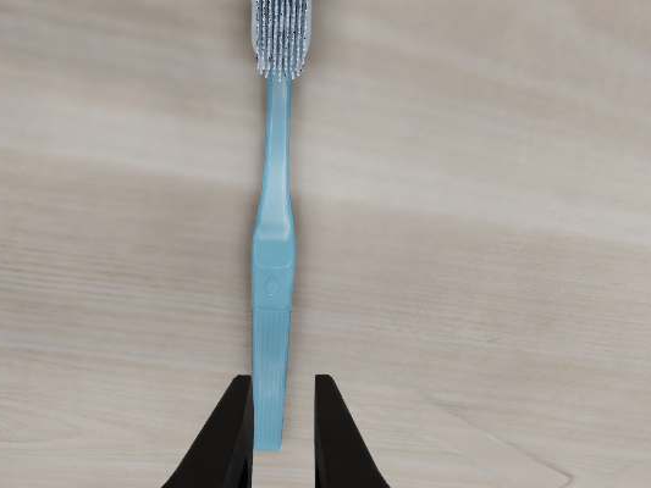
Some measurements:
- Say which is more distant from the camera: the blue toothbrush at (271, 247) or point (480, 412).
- Point (480, 412)
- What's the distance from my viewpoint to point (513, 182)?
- Roughly 15.6 centimeters
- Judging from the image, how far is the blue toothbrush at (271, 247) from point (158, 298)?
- Roughly 4.6 centimeters
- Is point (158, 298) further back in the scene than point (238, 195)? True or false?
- True
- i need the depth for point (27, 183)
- Roughly 15.2 centimeters
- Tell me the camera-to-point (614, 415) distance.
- Roughly 22.6 centimeters
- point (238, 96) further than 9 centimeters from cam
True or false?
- True
